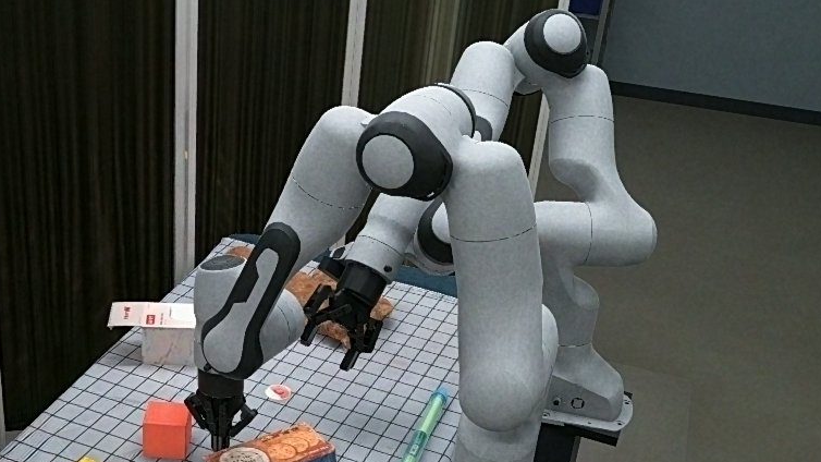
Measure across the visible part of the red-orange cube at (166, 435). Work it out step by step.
True size ≈ 9.3 cm
Edges: (165, 457), (168, 402)
Size in pixels = √((168 - 165)² + (457 - 402)²) = 55 px
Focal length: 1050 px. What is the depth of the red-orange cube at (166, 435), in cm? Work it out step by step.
Distance = focal length × true size / size in pixels = 1050 × 9.3 / 55 = 177.5 cm
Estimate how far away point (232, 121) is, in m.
2.491
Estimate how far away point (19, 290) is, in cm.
251.1
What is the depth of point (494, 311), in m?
1.322
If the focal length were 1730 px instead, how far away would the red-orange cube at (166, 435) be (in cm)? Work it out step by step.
Distance = focal length × true size / size in pixels = 1730 × 9.3 / 55 = 292.5 cm
